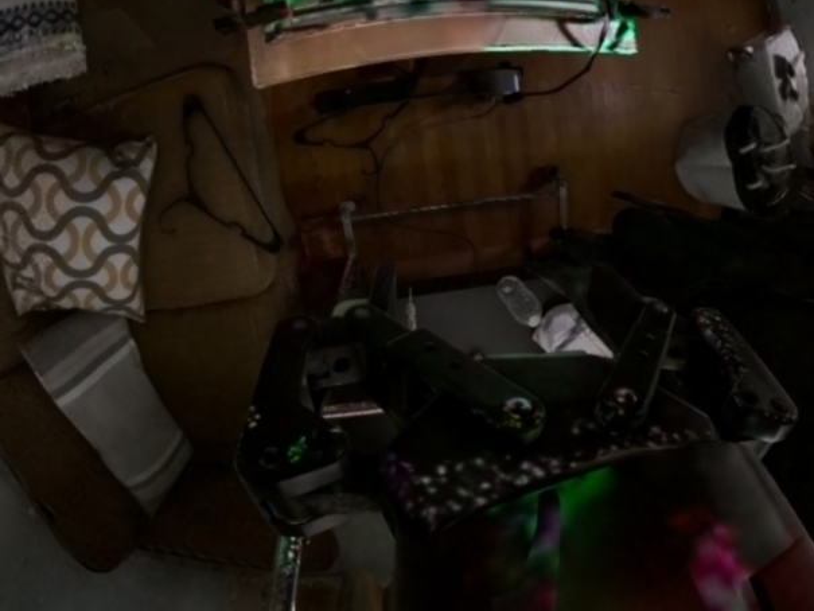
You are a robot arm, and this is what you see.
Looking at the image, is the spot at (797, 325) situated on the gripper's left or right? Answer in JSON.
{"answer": "right"}
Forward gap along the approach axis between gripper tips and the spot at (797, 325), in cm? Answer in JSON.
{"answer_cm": 9.0}
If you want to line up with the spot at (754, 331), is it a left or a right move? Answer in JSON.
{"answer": "right"}
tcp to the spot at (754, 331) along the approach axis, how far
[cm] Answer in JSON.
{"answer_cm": 13.5}
